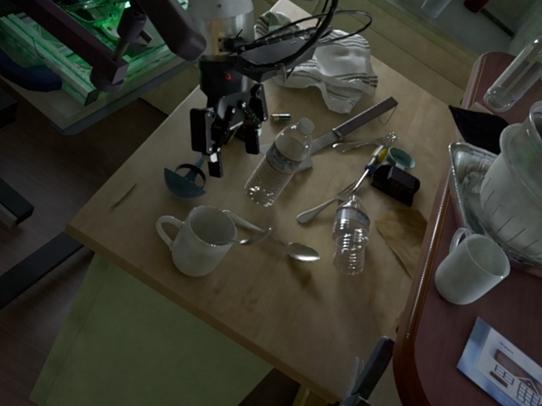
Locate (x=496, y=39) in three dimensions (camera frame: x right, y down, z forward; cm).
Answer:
(78.8, -56.9, 237.8)

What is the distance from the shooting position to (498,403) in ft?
3.283

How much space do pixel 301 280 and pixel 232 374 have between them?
0.276 m

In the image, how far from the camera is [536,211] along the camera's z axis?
1.126 m

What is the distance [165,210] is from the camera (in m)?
1.172

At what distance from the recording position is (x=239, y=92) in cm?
90.2

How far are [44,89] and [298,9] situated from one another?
813 mm

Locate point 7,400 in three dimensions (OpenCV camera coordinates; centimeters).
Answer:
(-68.8, 51.7, 176.6)

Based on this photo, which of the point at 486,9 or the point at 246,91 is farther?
the point at 486,9

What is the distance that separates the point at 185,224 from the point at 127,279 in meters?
0.296

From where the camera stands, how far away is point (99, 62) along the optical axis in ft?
2.458

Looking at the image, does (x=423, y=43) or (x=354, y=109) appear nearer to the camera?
(x=354, y=109)

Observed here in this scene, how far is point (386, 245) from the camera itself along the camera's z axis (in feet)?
4.514

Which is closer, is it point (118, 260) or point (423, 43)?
point (118, 260)

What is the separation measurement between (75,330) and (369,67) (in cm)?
94.5

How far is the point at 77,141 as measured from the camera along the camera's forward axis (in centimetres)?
245.7

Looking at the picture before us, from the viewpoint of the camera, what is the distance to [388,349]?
1.042m
